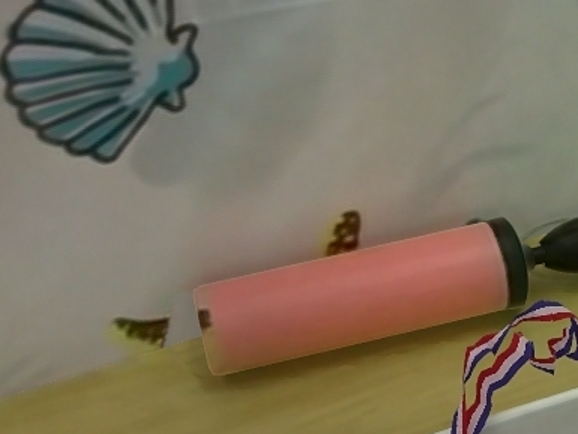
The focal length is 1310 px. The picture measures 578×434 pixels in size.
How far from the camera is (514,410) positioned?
583 mm

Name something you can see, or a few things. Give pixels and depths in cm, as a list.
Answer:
- pink hand pump (281, 310): 68.0 cm

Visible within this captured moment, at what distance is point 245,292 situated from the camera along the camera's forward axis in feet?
2.248

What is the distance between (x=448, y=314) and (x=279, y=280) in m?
0.092

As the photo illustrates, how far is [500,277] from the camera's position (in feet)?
2.265

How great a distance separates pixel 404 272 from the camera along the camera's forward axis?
687 millimetres

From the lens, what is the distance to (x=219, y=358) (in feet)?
2.234

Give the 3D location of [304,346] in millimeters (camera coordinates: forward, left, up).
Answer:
(688, -8, -68)

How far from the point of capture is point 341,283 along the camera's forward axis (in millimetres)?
685

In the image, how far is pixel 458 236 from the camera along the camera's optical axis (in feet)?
2.295

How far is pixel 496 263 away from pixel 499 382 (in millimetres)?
125

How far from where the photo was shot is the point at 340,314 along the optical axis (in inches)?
26.89

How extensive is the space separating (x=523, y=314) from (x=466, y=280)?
0.100 metres

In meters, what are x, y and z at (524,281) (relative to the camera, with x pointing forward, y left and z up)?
(0.692, -0.125, -0.034)
